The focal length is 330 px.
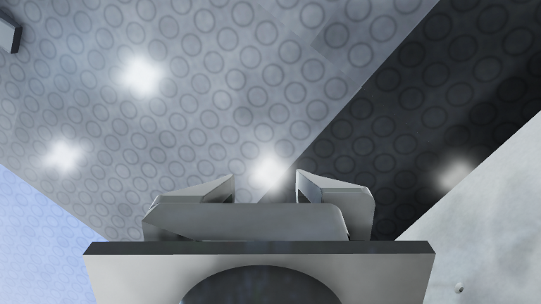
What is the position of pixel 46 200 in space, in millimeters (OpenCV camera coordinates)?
(-402, 87, 585)

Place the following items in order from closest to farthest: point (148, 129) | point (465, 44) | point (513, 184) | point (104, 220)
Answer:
point (513, 184)
point (465, 44)
point (148, 129)
point (104, 220)

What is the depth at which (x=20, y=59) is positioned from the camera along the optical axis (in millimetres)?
471

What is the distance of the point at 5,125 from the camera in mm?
533

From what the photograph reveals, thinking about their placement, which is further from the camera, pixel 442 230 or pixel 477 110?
pixel 477 110

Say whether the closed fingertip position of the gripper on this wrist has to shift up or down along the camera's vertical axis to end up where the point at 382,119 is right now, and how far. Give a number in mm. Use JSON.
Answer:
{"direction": "up", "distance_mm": 56}

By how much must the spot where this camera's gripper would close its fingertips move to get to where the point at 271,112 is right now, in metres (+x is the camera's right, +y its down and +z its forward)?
(0.005, -0.068, 0.213)

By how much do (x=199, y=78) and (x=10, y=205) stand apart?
1.603ft

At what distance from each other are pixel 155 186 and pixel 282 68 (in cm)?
27.7

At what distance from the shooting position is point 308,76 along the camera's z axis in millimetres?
383

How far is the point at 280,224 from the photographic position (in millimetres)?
110

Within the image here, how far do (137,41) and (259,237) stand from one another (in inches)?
15.40

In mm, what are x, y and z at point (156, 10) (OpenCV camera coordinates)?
(-138, -171, 394)

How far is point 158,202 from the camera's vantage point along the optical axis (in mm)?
119

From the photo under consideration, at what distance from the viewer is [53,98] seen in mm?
486

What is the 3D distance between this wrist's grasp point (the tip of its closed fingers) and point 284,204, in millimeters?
82

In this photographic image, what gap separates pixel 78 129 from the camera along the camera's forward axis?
49.9 cm

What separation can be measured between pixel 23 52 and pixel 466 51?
0.57 meters

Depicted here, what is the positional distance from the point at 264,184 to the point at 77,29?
0.32 meters

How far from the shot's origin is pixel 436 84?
35.4cm

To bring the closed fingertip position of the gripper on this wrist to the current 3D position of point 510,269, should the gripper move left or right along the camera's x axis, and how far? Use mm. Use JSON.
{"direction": "right", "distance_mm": 168}

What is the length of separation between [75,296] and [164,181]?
1.350ft

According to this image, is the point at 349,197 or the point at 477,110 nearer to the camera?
the point at 349,197

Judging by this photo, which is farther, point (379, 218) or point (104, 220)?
point (104, 220)

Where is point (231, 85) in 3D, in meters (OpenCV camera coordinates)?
(-0.049, -0.084, 0.410)

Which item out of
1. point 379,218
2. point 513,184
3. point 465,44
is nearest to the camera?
point 513,184

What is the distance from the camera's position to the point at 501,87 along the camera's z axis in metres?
0.34
